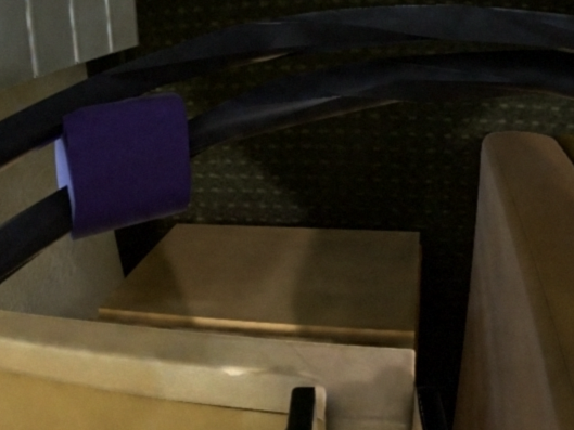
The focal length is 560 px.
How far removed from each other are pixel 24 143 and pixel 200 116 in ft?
0.06

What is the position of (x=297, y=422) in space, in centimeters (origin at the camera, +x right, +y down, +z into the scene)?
(0.2, 5.6, 14.2)

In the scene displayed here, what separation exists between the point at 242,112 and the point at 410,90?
0.02 metres

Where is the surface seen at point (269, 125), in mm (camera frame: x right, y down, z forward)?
(-2, -9, 57)

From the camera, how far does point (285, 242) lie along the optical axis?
2.614 feet

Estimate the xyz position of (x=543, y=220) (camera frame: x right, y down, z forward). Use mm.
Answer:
(222, 3, 450)

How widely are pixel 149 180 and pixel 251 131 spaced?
14mm

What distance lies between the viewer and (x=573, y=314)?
322 mm

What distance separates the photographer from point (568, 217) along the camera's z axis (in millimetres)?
449

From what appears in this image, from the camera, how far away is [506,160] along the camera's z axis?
0.60 metres

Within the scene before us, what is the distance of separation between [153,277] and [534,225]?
0.48 metres

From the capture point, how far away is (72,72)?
2.453 ft

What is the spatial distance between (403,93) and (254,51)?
0.02m

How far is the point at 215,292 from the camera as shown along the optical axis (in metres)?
0.68

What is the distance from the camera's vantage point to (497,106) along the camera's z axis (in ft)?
2.53

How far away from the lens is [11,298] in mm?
641

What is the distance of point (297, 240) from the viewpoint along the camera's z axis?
797 millimetres
